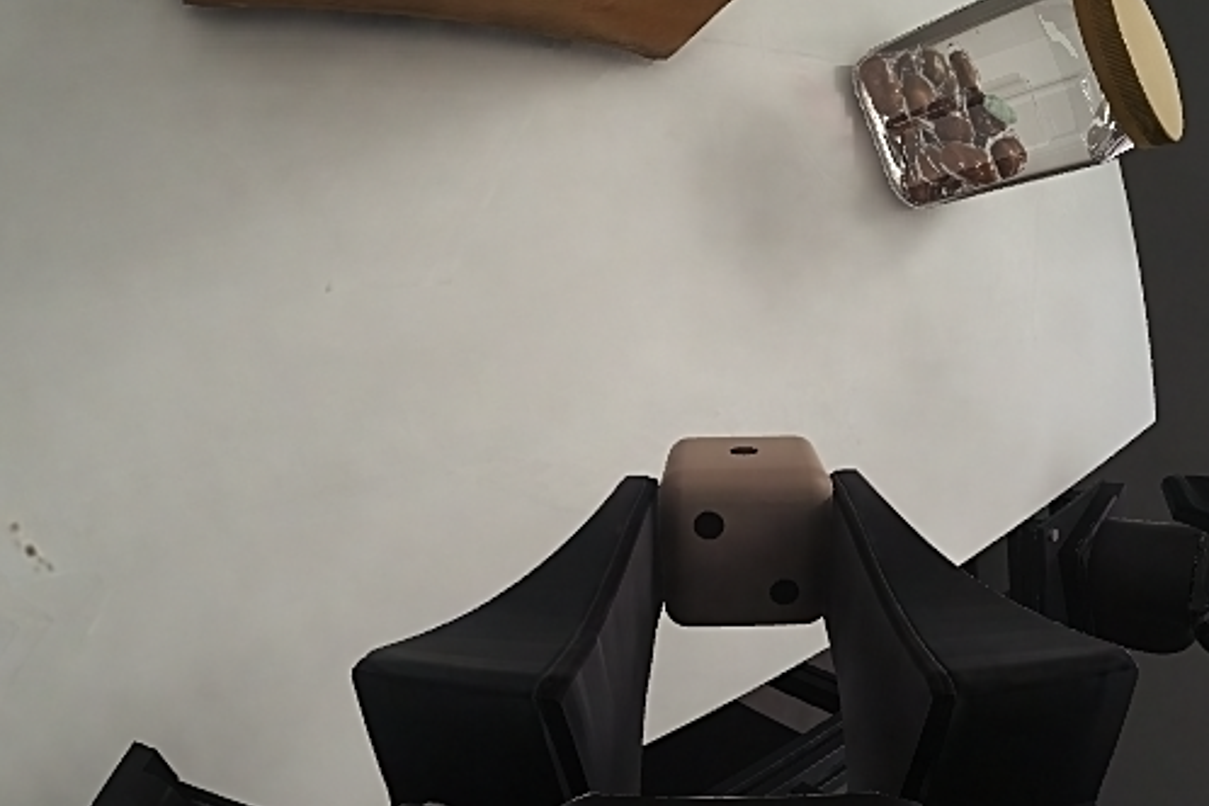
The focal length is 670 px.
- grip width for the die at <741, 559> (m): 0.029
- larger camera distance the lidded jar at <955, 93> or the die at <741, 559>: lidded jar
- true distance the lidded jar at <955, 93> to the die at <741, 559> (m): 0.280
